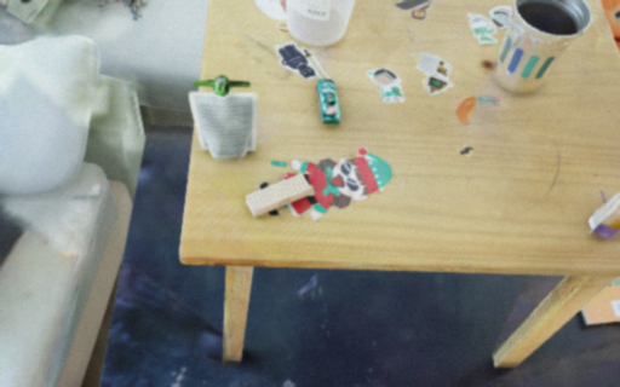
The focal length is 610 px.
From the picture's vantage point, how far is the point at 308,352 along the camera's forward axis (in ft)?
3.887

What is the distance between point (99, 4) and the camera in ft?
5.235

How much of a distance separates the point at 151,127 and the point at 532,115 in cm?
89.7

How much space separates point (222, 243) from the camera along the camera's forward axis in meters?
0.701

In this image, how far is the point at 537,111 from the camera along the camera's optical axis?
83.7 cm

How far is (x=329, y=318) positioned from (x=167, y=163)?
0.505m

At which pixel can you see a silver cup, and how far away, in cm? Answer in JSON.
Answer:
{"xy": [547, 40], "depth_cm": 74.9}

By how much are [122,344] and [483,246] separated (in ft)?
2.456

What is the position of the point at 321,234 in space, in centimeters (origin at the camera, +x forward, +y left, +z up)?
(71.7, -1.3, -4.7)

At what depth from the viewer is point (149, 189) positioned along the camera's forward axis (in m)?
1.344

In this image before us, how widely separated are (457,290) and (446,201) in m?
0.573

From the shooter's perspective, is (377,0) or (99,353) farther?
(99,353)

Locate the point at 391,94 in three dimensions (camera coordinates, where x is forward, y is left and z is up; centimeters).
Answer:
(83.3, -11.1, 13.4)

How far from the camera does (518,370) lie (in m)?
1.197

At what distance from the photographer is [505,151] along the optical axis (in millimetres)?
798

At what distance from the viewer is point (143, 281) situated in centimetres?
123.4

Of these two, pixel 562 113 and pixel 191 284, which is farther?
pixel 191 284

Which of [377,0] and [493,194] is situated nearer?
[493,194]
